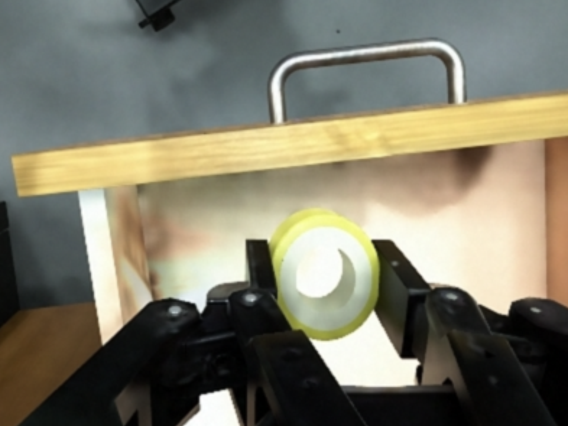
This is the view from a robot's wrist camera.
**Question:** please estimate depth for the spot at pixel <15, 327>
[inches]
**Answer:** 33

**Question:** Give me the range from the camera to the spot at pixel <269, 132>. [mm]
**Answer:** 213

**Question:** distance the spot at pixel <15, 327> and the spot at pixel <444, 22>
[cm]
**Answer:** 102

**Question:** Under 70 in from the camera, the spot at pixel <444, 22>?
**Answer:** yes

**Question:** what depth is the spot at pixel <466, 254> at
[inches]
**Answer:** 14

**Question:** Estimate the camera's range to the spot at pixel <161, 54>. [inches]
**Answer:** 38

